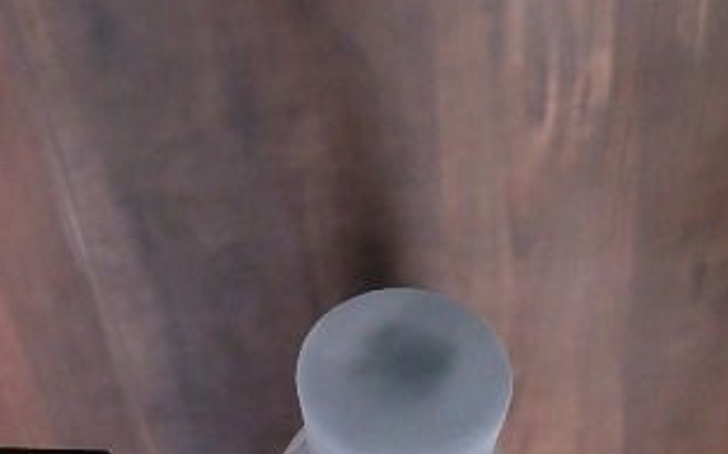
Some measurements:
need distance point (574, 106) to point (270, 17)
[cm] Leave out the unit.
9.0
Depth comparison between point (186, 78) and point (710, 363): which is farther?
point (710, 363)
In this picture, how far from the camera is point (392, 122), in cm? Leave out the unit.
14.0
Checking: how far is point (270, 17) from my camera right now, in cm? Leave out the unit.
13.2
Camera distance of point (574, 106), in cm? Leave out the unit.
14.0
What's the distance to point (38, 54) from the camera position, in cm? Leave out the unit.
13.4
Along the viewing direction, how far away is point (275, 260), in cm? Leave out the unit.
15.3
